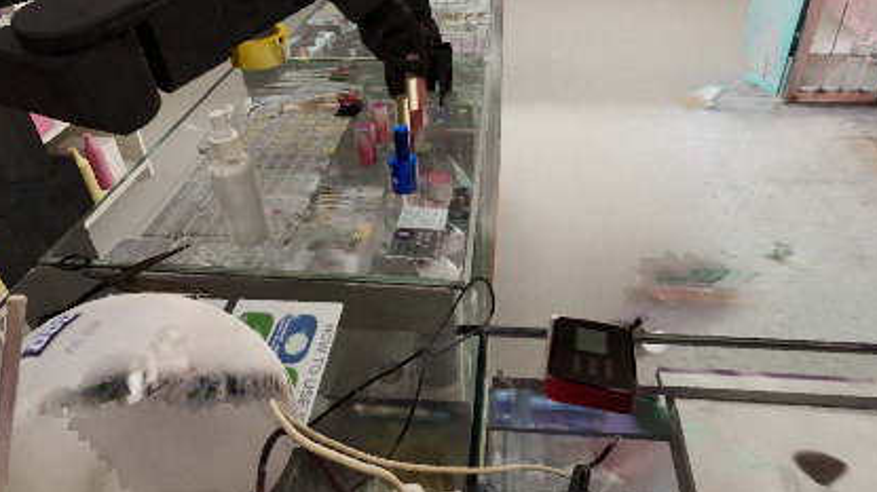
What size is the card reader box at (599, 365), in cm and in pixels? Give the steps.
True size ≈ 6.9 cm
Edges: (545, 356), (635, 372)
Size in pixels = √((635 − 545)² + (372 − 356)²) = 91 px
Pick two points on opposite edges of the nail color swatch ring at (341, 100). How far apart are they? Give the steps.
True size ≈ 12.3 cm
Edges: (281, 104), (363, 104)
Size in pixels = 363 − 281 = 82 px
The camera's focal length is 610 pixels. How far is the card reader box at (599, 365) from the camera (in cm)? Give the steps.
Distance = focal length × true size ÷ size in pixels = 610 × 6.9 ÷ 91 = 46.3 cm
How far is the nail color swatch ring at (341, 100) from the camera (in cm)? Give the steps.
Distance = focal length × true size ÷ size in pixels = 610 × 12.3 ÷ 82 = 91.5 cm
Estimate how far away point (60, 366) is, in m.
0.395
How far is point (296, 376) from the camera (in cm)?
50.7
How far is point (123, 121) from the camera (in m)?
0.556
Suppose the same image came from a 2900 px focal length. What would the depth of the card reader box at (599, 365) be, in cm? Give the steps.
Distance = focal length × true size ÷ size in pixels = 2900 × 6.9 ÷ 91 = 219.9 cm
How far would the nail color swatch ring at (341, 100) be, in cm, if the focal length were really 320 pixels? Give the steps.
Distance = focal length × true size ÷ size in pixels = 320 × 12.3 ÷ 82 = 48.0 cm
